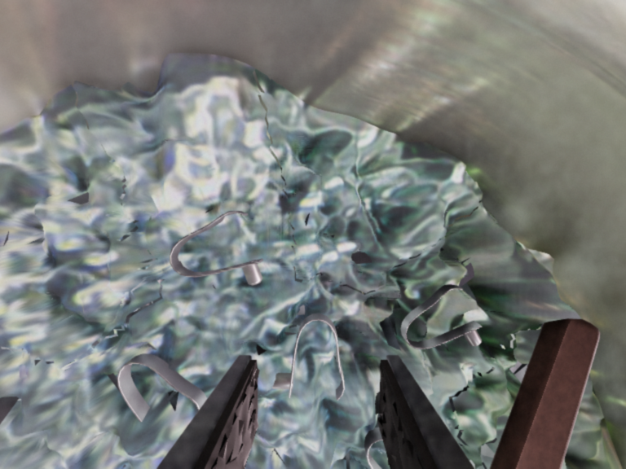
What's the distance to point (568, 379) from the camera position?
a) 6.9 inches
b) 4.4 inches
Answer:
b
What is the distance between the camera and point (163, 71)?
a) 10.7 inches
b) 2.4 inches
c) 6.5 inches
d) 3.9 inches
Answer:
d
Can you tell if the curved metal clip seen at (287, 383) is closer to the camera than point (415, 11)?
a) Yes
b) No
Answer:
b
